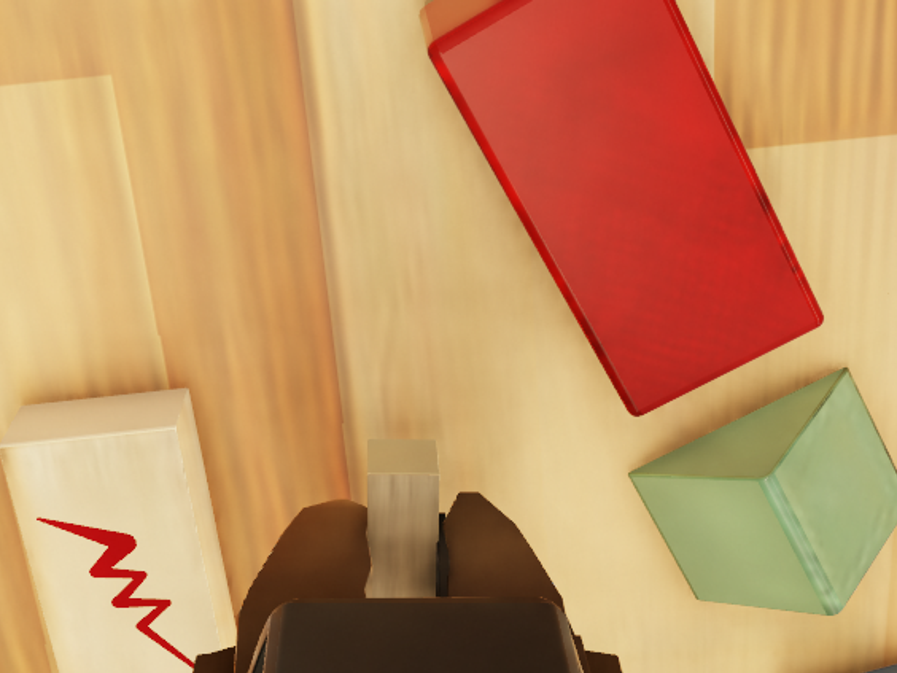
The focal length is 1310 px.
Q1. What gripper opening do I need for the green triangular block located at <810, 532> in cm? Number only.
A1. 4.0

Q2. Which is at less depth: the green triangular block located at <810, 532> or the red arch block located at <664, 218>?
A2. red arch block

Q3. how far away is the red arch block located at <664, 218> from the green triangular block located at <810, 532>
(Unit: cm) Number only.
A3. 6.4

